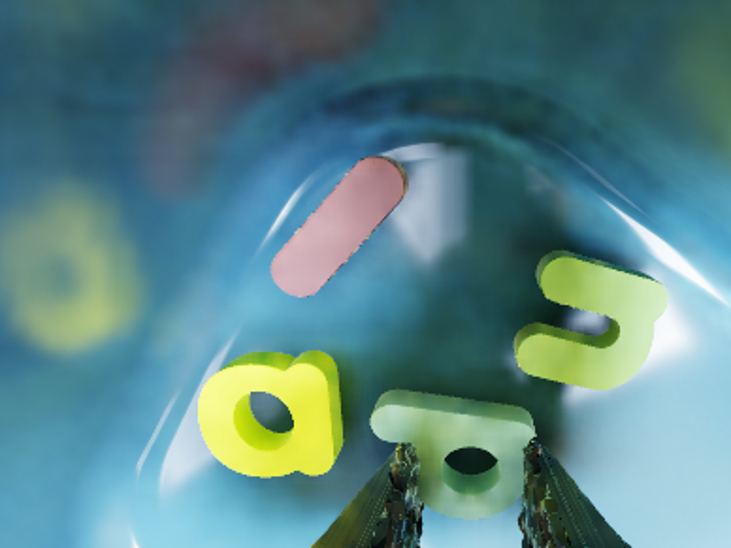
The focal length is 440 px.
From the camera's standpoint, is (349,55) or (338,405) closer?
(349,55)

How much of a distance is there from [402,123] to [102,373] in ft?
0.207

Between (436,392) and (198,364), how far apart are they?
46 mm

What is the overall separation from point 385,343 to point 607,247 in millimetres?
47

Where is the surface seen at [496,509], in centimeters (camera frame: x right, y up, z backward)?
(2.8, -4.9, -8.4)

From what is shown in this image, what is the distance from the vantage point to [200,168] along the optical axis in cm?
7.2

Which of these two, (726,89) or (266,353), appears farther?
(266,353)

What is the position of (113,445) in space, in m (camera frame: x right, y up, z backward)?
(-0.043, -0.034, -0.104)

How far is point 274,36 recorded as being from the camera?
5.4 cm

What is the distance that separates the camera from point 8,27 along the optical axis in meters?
0.043

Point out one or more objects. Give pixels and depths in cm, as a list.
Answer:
- yellow letter (277,375): 8.9 cm

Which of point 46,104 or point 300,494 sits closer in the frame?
point 46,104

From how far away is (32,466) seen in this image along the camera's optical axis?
8.9 cm

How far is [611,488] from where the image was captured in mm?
84

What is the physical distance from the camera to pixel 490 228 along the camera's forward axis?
0.256 ft

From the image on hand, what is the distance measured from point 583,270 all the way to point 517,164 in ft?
0.073

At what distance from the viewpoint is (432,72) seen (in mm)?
67

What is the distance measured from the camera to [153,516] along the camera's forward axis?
0.112 m
